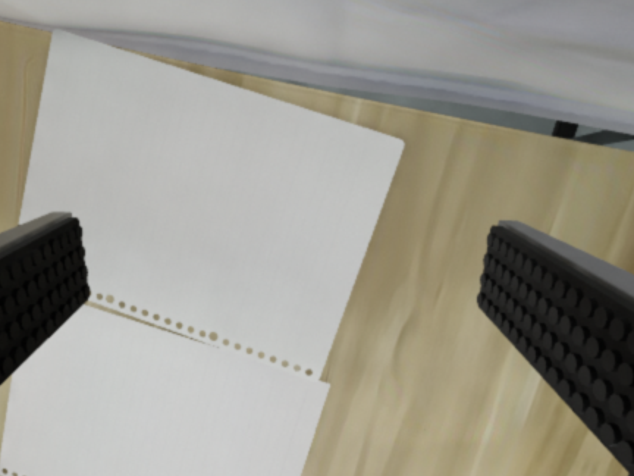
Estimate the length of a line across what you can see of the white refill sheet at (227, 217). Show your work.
Real size ≈ 25.5 cm
Edge pixels: (30, 151), (362, 262)
Apparent size = √((362 − 30)² + (262 − 151)²) = 350 px
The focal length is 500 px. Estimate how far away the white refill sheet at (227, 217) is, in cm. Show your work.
Distance from the camera = focal length × real size ÷ apparent size = 500 × 25.5 ÷ 350 = 36.4 cm
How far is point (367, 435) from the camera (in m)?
0.377
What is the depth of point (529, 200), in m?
0.325
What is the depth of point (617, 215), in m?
0.319
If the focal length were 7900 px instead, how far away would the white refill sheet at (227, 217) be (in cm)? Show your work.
Distance from the camera = focal length × real size ÷ apparent size = 7900 × 25.5 ÷ 350 = 575.6 cm
